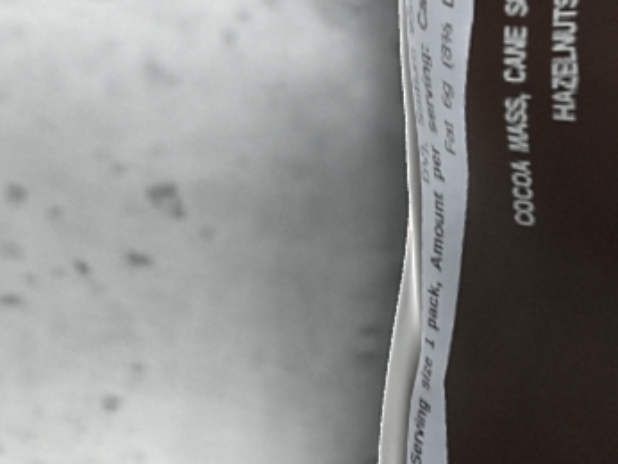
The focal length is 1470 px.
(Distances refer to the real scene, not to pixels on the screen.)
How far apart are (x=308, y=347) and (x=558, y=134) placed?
5.1 cm

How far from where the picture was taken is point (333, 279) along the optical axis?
0.145 meters

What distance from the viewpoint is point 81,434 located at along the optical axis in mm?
156

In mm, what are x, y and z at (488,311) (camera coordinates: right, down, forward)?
(14, 6, 117)

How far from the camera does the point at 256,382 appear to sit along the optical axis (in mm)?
152

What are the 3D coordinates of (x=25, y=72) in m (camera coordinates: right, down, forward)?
(-0.026, -0.015, 0.135)

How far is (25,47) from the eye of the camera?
0.439ft

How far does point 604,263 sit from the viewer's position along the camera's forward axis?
0.360 ft

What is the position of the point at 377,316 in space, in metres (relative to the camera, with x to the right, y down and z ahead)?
(0.007, 0.008, 0.147)

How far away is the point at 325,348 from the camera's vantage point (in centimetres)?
14.9

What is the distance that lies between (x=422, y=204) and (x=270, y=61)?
24 mm

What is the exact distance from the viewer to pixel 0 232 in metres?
0.144

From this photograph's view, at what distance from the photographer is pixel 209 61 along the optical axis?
0.438 ft

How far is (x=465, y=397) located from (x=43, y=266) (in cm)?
4.7

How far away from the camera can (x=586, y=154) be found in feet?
0.345
